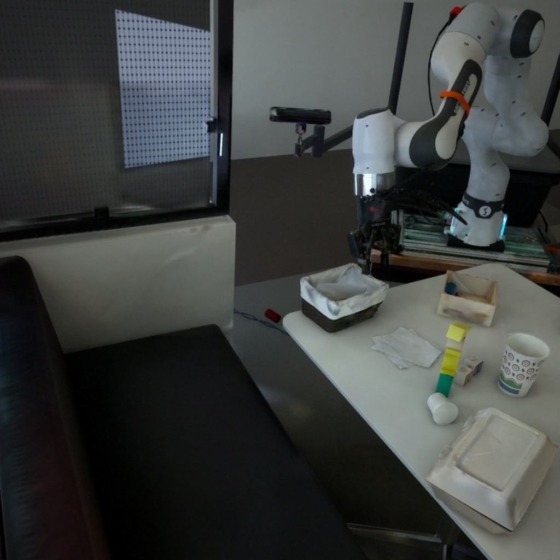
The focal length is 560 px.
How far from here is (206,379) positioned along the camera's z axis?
1.55m

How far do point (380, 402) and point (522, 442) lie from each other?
0.28 m

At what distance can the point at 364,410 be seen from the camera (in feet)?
3.64

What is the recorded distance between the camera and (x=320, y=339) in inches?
51.40

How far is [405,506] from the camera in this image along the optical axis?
1.78 m

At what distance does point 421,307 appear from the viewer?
1.45m

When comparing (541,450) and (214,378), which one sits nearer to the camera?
(541,450)

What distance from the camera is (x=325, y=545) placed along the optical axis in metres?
1.14

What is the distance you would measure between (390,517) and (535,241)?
0.99 m

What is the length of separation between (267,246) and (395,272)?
155.3cm

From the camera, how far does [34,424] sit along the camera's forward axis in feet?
2.99

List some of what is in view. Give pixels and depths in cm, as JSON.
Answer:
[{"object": "basket", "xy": [322, 309], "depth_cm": 130.8}, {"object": "patterned paper cup", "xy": [515, 379], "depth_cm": 114.5}, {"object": "white takeout container", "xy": [468, 469], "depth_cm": 90.1}, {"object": "wooden box", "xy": [467, 295], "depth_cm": 150.6}, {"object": "white napkins", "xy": [406, 348], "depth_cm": 128.8}]

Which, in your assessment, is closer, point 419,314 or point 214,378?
point 419,314

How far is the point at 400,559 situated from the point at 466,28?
1.42 metres

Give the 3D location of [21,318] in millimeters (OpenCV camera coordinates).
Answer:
(-538, 79, 1164)

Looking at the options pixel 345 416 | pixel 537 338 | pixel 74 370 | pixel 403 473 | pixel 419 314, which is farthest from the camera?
pixel 345 416

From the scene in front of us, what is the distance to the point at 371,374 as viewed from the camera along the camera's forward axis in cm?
120.7

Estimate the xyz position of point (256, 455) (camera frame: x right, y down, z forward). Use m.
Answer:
(-0.057, 0.417, 1.328)
